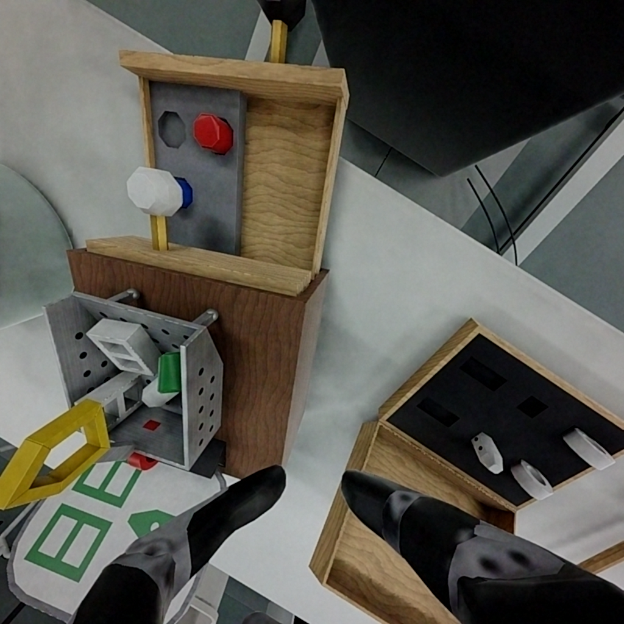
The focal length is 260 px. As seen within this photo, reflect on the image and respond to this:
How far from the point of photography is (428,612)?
0.204 metres

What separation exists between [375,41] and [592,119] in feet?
2.772

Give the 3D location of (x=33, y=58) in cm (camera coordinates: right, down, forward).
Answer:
(-21.6, -19.6, 19.9)

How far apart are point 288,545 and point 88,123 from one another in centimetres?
52.4

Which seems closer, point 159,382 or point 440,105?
point 159,382

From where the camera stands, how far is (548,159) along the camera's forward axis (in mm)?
803

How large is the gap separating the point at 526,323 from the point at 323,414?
190mm

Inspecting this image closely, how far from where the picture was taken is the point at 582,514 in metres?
0.240

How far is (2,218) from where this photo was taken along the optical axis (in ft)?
0.659

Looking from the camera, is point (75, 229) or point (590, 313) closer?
point (590, 313)

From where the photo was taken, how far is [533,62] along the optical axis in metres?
0.249

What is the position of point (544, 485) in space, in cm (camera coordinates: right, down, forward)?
(18.3, 13.7, 20.2)

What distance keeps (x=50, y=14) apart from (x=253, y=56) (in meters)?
0.826

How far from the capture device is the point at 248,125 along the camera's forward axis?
0.174 m

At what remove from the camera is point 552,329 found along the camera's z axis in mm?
189

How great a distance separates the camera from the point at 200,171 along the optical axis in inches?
7.14
